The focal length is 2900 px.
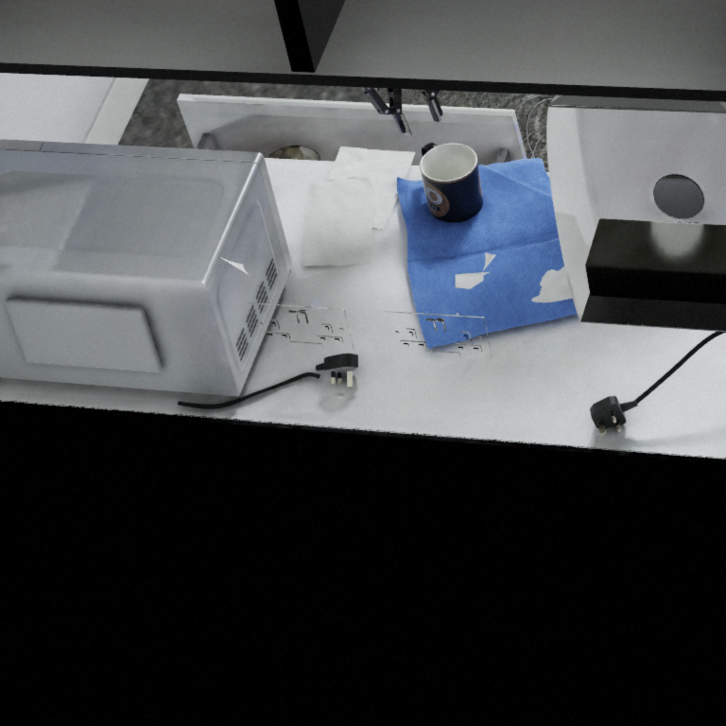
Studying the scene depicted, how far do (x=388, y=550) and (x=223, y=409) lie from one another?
34.2 centimetres

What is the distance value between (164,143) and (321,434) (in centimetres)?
206.4

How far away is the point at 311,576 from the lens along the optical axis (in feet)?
14.831

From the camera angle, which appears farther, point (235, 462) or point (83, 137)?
point (83, 137)

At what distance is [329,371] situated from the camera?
431.0 centimetres

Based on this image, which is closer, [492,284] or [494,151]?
[492,284]

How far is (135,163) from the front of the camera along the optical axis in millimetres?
4365

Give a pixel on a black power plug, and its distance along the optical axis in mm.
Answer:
(350, 365), 4290 mm

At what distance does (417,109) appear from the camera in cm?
483.3

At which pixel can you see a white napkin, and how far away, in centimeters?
[337,226], 456.7 centimeters

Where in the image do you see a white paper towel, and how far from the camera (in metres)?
(343, 169), 4.659 metres

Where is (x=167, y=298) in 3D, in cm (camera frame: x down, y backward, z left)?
(-9.4, -419.2, 28.2)

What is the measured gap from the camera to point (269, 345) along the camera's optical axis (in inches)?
173.46

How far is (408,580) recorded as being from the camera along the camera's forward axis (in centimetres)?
446.3

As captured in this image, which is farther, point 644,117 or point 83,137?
point 83,137

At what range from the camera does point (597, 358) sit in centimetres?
426.4

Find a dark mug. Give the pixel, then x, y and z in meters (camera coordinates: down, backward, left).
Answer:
[441,164], at (-0.311, -4.543, -0.124)

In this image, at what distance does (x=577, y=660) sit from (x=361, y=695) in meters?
0.409

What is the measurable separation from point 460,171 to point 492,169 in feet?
0.203

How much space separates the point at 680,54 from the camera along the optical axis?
3655 mm

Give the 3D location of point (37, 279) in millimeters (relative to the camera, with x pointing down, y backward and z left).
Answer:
(-122, -4241, 477)
